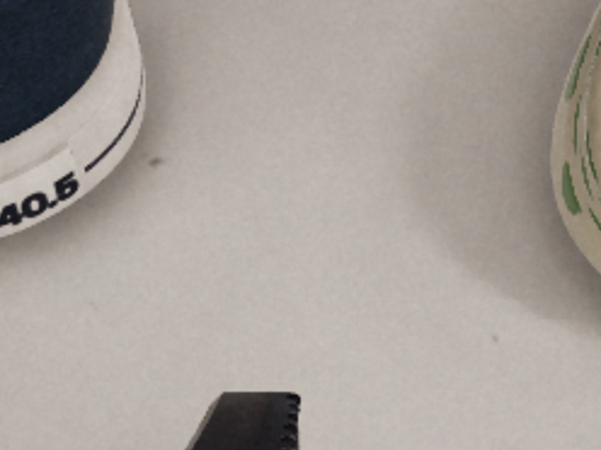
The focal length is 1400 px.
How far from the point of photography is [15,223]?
0.261 meters

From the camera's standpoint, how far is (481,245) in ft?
0.876

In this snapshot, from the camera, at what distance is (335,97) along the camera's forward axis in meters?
0.288

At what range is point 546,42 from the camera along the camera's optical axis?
11.51 inches

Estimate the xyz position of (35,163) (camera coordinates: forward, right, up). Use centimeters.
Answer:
(25.4, -4.7, 1.1)

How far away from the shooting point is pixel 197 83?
0.292m

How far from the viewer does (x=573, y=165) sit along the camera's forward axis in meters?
0.252

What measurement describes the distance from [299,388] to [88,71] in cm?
6.8

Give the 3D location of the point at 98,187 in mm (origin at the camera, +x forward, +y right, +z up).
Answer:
(280, -40, 7)

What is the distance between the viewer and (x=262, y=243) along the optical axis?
0.270 m

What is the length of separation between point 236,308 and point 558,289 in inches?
2.38

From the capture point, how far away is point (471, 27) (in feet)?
0.970

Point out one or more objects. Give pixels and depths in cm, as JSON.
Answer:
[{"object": "dark blue shoe", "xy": [20, 73], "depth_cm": 24.0}]
